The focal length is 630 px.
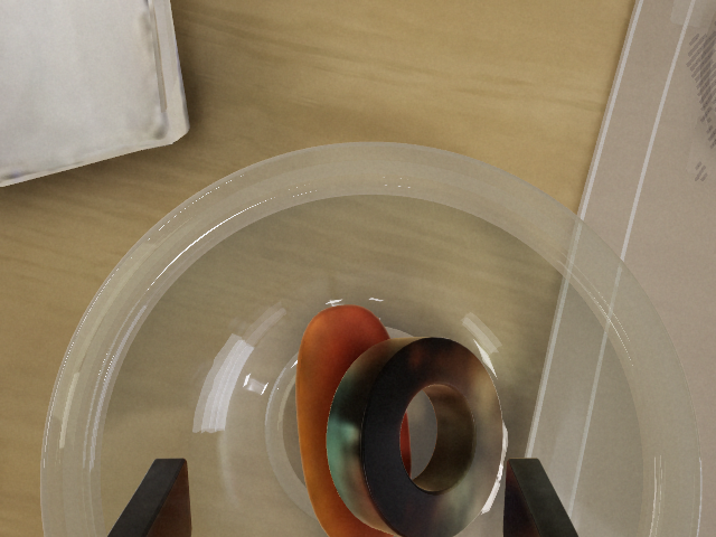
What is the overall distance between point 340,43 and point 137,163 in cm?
9.8

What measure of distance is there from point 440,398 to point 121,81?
0.514 feet

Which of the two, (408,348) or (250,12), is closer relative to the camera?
(408,348)

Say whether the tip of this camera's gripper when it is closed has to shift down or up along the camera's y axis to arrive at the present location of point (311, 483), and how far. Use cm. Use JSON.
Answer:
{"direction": "down", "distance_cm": 2.2}

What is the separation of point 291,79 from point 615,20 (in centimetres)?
13.9

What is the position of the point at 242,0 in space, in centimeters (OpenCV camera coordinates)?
(-4.9, -11.3, 26.4)

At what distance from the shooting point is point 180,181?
0.835 ft

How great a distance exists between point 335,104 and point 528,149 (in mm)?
82

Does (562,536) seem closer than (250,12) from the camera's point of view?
Yes

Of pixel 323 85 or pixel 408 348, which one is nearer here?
pixel 408 348

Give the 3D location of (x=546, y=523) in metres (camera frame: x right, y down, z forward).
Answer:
(0.036, 0.049, 0.121)

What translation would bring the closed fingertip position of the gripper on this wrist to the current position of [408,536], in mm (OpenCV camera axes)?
(18, 30, 37)

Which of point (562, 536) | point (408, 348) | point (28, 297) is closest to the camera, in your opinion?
point (562, 536)

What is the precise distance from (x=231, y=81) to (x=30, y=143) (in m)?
0.082

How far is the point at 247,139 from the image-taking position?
0.257 m

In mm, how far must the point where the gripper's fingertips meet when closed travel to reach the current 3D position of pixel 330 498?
64

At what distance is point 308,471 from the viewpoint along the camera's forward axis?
0.713 feet

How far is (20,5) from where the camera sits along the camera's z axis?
0.218 meters

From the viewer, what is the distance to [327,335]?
218mm

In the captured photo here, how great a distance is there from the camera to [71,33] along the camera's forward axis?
0.711 feet

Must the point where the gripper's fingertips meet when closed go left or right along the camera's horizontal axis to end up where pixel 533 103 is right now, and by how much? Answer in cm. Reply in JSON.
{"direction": "right", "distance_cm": 7.5}

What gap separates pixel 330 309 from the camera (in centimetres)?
22.5

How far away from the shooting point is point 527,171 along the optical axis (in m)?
0.256

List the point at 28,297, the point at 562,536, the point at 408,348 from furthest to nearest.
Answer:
the point at 28,297 > the point at 408,348 > the point at 562,536

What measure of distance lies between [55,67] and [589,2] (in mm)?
213

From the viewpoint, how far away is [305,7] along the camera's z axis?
0.865 ft

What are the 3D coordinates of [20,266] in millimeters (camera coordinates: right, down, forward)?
(-135, -1, 250)
